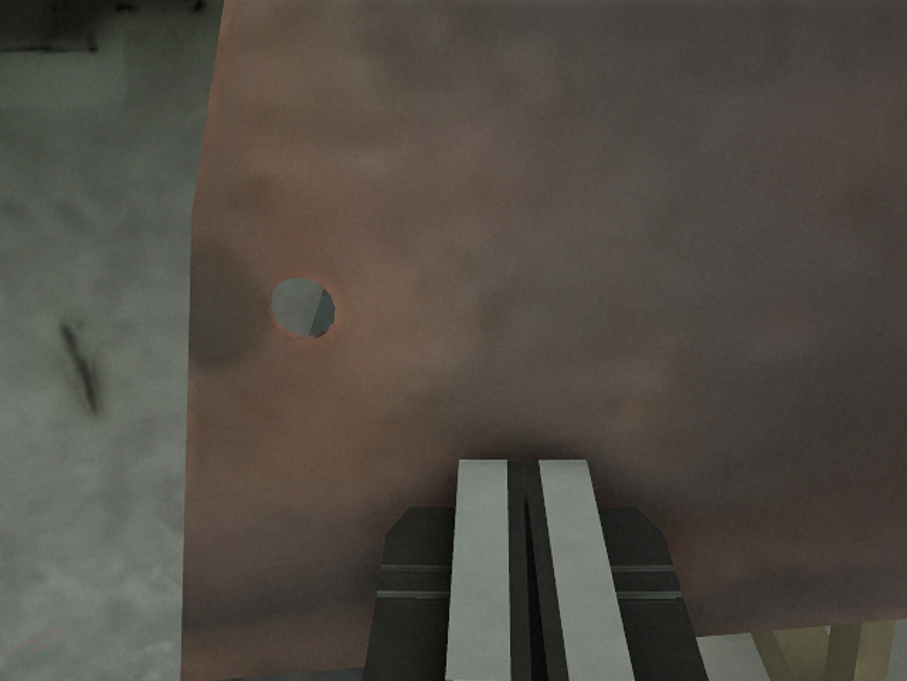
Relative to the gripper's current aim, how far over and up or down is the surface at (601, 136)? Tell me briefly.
0.7 centimeters right and 4.5 centimeters up should do it.
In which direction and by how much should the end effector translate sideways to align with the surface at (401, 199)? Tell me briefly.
My estimate is 1.2 centimeters left.
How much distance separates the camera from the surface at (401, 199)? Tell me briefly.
Close to 10.8 centimeters.
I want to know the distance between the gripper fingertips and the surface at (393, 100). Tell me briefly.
The gap is 5.0 centimeters.
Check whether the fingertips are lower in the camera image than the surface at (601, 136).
Yes.
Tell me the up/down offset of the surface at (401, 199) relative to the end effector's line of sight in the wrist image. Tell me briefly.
Around 3.8 centimeters up, I think.
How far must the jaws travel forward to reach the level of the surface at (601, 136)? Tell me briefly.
0.6 centimeters or so.
